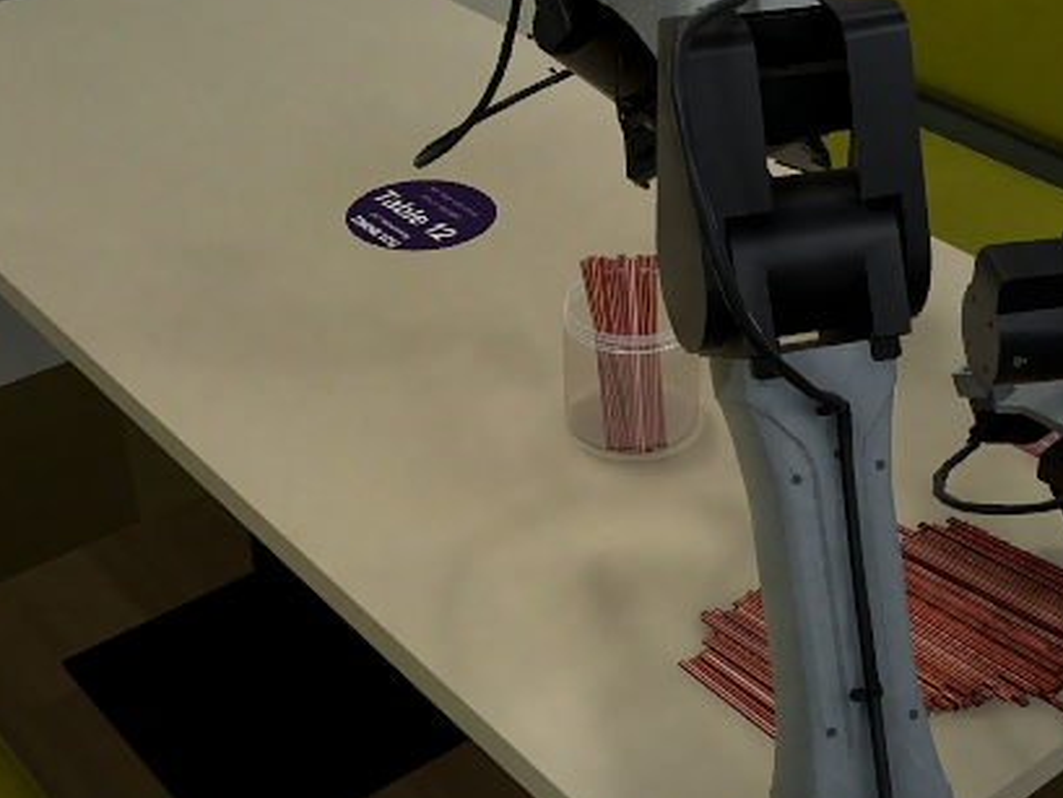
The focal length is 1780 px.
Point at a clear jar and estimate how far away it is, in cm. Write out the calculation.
Pixel: (635, 401)
Edge pixels: (564, 371), (698, 366)
Apparent size = √((698 - 564)² + (371 - 366)²) = 134 px
Real size ≈ 8.8 cm
Depth = focal length · real size / apparent size = 1780 · 8.8 / 134 = 116.9 cm
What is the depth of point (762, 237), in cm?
65.4
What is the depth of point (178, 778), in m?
1.912
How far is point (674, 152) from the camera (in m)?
0.660
